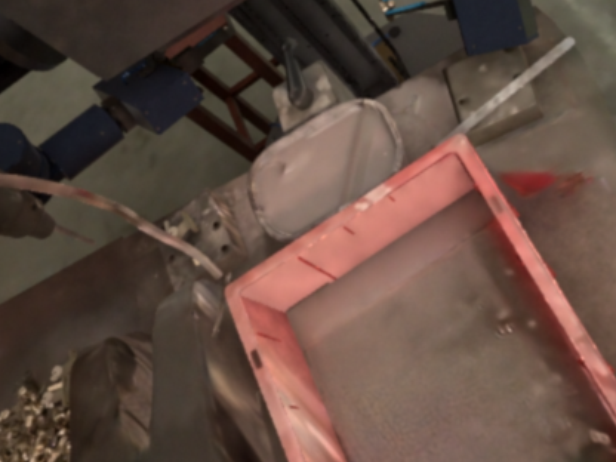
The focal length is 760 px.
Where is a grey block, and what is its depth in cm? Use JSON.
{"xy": [487, 74], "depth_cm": 90.6}
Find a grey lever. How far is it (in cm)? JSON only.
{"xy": [295, 96], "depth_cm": 98.7}
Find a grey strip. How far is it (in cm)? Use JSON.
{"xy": [541, 65], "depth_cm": 88.0}
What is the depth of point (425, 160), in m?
0.787
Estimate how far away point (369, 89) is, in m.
1.534
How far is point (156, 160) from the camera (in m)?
2.314
